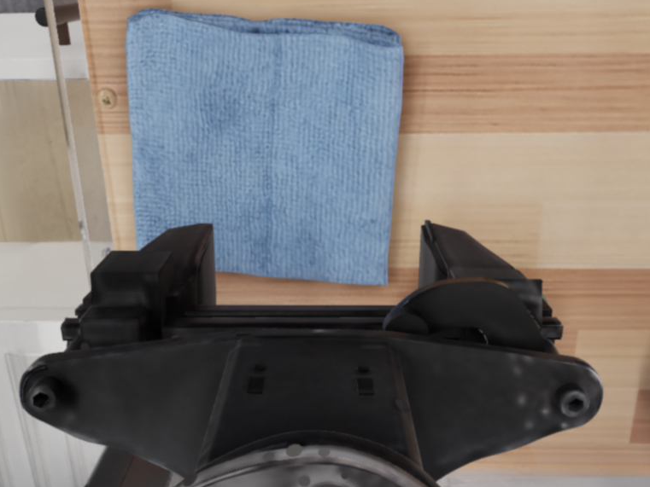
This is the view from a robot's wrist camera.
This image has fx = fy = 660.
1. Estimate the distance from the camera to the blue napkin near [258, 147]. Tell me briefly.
Looks like 10.1 in.
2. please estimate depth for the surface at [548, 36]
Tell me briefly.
About 9.6 in from the camera.
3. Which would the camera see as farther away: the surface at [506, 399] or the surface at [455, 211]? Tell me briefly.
The surface at [455, 211], by depth.
